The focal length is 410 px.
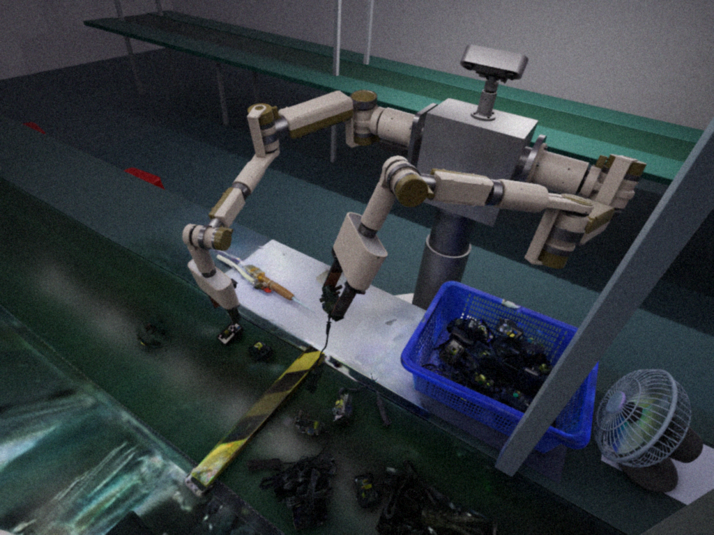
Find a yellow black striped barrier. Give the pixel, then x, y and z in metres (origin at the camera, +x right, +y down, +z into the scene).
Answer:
(302,370), at (-0.154, 0.289, 1.139)

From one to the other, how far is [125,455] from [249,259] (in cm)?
75.3

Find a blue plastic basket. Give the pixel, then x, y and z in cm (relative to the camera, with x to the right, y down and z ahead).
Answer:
[450,292], at (29.4, 8.0, 128.0)

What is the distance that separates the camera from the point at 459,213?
1225 mm

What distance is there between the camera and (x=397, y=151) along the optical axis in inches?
50.02

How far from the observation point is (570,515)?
0.928 meters

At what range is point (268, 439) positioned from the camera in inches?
40.06

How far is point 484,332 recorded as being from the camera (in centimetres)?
120.7

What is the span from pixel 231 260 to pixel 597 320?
1223 millimetres

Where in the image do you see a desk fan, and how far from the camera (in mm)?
(653, 425), 881 mm

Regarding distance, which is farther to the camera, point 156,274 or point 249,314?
point 156,274

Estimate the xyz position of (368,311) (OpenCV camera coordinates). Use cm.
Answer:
(3.9, 14.9, 136.1)

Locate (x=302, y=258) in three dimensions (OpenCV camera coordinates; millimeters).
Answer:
(-206, -33, 1549)

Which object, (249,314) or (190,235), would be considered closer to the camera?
(190,235)

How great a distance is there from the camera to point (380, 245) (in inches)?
29.87

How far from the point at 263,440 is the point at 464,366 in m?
0.587

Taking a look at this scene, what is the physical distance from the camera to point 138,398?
1.079 meters

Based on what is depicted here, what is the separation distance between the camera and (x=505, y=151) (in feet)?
3.464

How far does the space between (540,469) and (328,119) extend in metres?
1.094

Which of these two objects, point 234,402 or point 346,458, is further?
point 234,402
